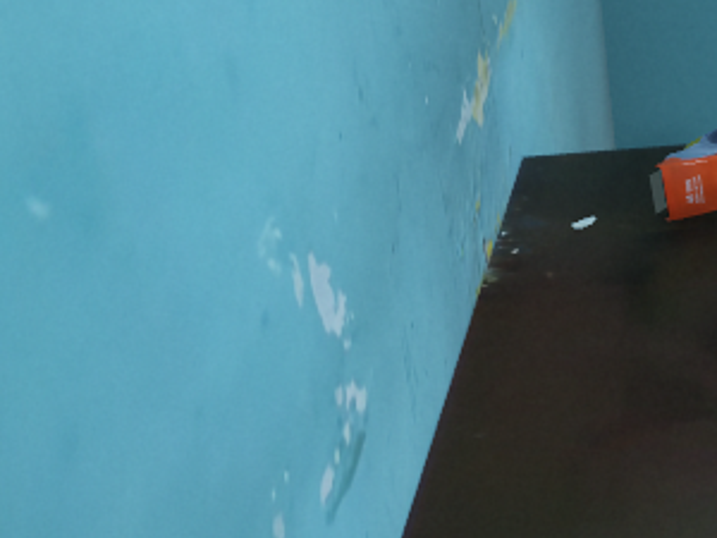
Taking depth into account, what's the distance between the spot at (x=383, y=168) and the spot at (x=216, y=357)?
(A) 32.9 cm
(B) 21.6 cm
A
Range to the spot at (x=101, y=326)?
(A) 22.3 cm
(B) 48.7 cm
B
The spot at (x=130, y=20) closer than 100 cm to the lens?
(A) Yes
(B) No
A
